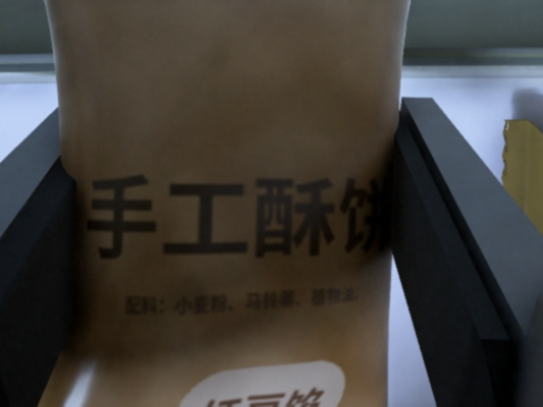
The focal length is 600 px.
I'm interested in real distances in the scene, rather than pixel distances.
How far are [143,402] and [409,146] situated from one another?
0.04m

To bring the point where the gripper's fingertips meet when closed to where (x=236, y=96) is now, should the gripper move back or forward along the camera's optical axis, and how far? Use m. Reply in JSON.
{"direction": "back", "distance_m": 0.021}

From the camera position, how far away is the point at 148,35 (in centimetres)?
6.1

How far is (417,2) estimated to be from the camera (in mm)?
177

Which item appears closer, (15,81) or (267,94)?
(267,94)

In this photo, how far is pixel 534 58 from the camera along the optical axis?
13.9cm

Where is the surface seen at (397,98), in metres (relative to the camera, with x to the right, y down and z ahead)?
(0.015, -0.013, 0.073)

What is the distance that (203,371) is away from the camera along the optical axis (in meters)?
0.06

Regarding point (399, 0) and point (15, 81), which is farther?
point (15, 81)

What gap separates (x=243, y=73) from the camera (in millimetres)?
62

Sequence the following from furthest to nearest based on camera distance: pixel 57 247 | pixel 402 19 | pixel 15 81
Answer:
pixel 15 81 → pixel 402 19 → pixel 57 247

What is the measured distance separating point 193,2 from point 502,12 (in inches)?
5.59

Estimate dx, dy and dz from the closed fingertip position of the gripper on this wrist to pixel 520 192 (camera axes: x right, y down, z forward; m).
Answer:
(0.072, 0.006, 0.084)

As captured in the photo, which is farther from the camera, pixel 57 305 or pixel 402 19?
pixel 402 19

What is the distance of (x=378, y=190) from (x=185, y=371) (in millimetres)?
29

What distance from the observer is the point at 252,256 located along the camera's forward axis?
0.198 feet

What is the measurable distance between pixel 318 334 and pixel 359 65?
0.03m

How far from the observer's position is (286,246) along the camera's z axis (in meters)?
0.06

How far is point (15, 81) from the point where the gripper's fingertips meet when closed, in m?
0.12

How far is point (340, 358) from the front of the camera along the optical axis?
0.07m

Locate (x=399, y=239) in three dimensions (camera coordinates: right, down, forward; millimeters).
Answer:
(14, 4, 66)

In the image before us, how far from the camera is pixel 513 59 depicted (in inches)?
5.52

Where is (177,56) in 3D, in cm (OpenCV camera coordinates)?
(-0.9, -1.5, 6.1)

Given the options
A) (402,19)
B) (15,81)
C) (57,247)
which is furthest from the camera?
(15,81)

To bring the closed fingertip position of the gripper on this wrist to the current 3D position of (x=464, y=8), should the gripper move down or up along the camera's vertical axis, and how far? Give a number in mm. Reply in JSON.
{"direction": "up", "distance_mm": 49}

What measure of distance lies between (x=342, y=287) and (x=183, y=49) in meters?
0.03
